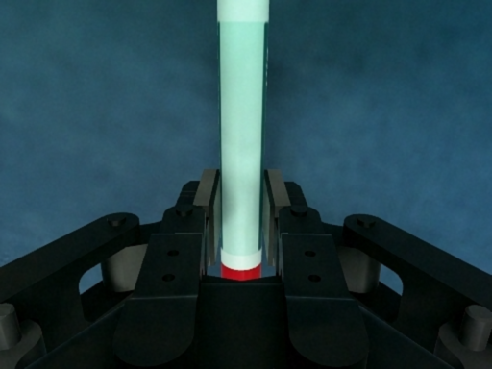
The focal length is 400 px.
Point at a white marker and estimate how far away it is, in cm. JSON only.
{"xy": [251, 36], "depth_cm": 12.6}
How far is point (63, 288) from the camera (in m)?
0.091
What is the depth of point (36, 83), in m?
0.204
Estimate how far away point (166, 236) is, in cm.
9.2
